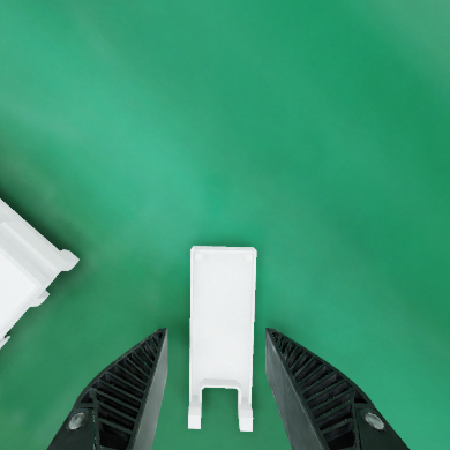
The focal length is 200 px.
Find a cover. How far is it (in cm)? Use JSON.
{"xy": [222, 368], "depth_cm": 12.5}
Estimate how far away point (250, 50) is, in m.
0.112
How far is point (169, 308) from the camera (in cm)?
12.5
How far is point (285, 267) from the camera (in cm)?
12.1
